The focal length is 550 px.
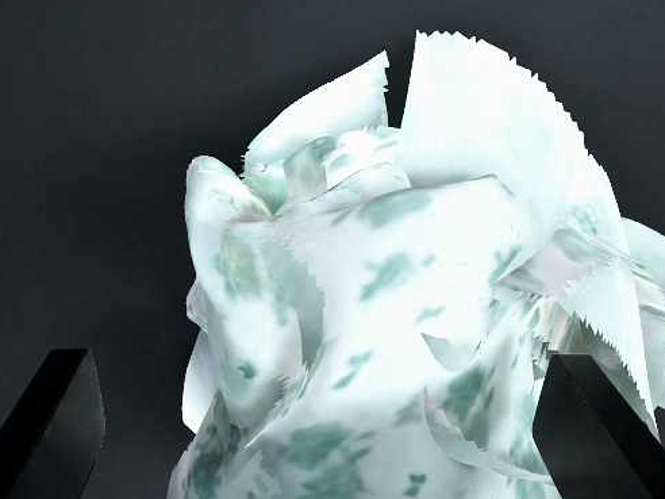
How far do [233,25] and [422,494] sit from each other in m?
0.110

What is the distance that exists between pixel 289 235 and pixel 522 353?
63 mm

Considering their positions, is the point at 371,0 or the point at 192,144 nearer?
the point at 371,0

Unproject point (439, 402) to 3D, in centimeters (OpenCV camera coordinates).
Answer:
(2.0, 2.8, 10.3)

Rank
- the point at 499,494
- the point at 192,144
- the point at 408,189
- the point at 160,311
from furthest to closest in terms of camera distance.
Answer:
the point at 160,311, the point at 192,144, the point at 499,494, the point at 408,189

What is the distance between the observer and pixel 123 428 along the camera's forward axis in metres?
0.200

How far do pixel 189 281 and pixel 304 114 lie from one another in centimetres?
6.9

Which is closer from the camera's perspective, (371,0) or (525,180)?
(525,180)

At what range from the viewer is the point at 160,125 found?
14.3 cm

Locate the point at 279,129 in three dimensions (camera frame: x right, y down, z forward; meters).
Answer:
(-0.012, -0.026, 0.121)

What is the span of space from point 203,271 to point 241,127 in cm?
5.2

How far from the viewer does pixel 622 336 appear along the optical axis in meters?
0.107

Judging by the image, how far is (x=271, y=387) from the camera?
10.7cm

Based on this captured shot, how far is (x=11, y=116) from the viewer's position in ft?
0.482

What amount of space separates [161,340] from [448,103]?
0.388 ft

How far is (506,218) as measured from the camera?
96 millimetres

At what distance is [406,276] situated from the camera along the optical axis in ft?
0.298

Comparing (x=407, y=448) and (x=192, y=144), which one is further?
(x=192, y=144)

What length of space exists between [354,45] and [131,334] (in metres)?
0.114

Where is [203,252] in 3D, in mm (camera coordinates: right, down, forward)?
(-25, 1, 104)

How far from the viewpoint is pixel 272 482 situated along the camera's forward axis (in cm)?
10.3

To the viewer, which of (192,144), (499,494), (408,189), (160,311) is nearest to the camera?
(408,189)

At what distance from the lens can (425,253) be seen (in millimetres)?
91
